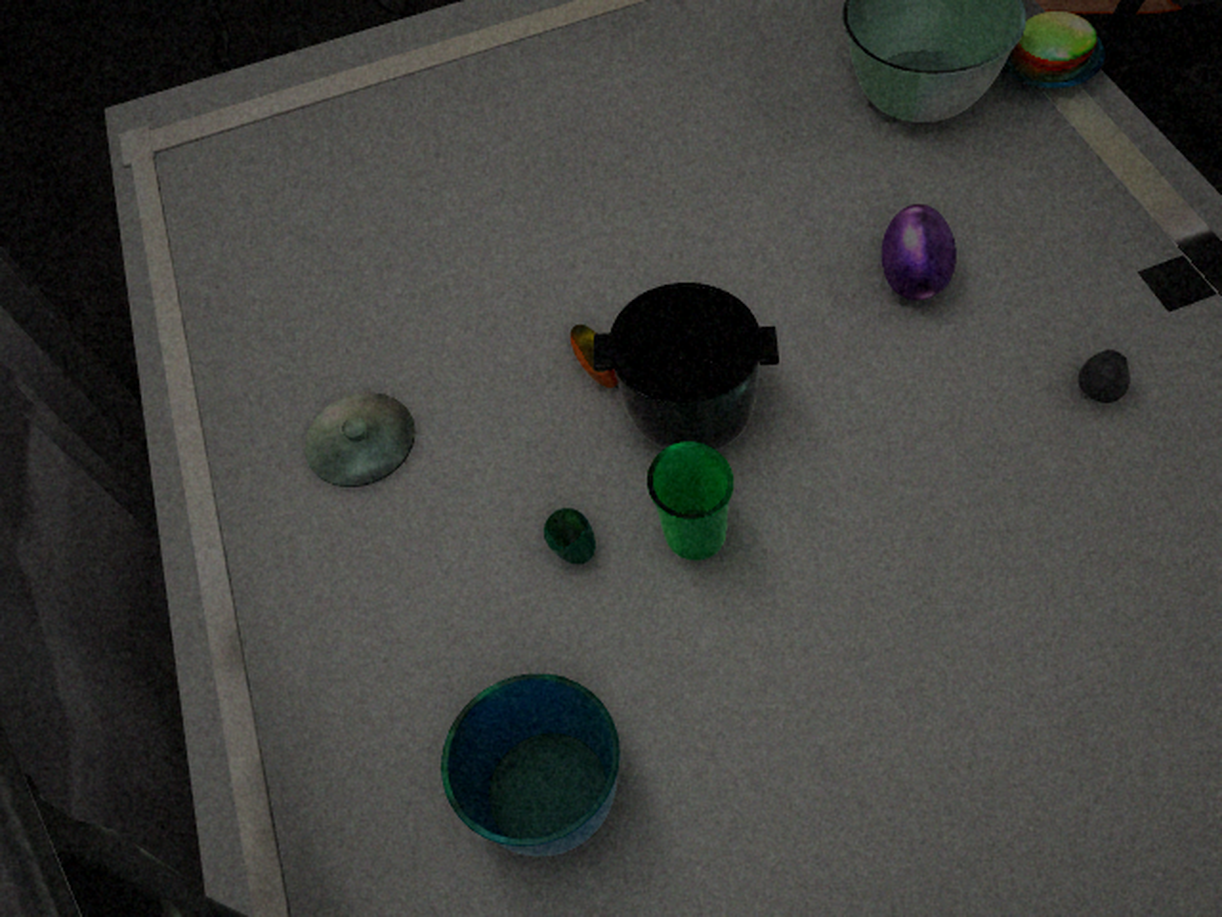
(1) What does the blue container @ x=543, y=736 measure across, in millimetres? Format: JSON
Solution: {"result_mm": 111}
(2) What does the pale green lid @ x=346, y=453 measure across, in millimetres? Format: JSON
Solution: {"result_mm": 91}
(3) What does the purple toy @ x=909, y=270 measure across, in millimetres? Format: JSON
Solution: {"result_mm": 59}
